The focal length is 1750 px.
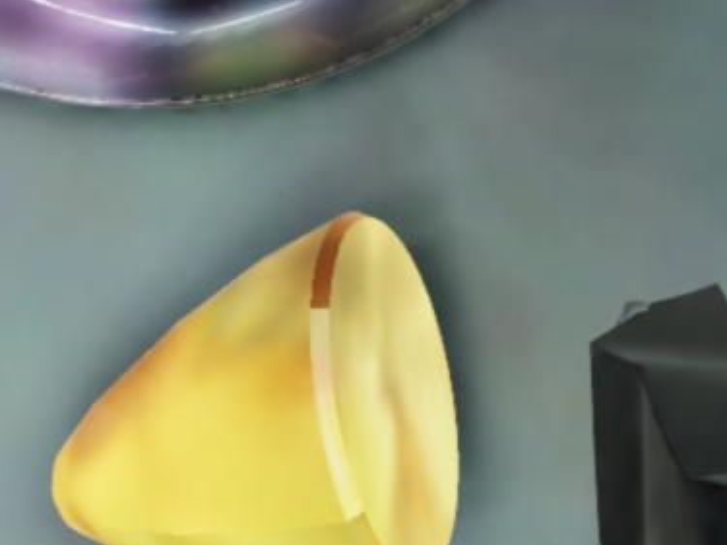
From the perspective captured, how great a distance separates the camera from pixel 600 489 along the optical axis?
96 millimetres

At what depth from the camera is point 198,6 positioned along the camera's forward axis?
0.611 feet

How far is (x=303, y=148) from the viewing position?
198mm

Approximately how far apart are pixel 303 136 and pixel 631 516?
0.110 meters

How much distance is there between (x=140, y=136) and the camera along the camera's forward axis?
0.199 meters

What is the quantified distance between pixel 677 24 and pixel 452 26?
0.025m

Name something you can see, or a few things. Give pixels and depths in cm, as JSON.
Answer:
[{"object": "food wedge", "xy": [340, 332], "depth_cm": 16.5}]

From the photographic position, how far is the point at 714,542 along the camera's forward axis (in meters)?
0.078

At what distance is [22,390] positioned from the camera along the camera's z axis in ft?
0.658

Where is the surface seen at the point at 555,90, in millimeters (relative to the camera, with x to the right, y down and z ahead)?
(21, -20, 196)

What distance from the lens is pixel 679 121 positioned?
19.5 cm

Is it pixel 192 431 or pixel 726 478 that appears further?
pixel 192 431

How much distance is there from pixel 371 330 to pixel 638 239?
3.9cm

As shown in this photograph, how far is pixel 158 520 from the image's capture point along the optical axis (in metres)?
0.176

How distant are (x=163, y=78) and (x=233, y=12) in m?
0.011

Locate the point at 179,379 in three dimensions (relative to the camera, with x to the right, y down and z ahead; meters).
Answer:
(-0.018, 0.010, 0.173)

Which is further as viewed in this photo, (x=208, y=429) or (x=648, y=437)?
(x=208, y=429)

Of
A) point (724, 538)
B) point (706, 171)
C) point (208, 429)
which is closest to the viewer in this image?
point (724, 538)
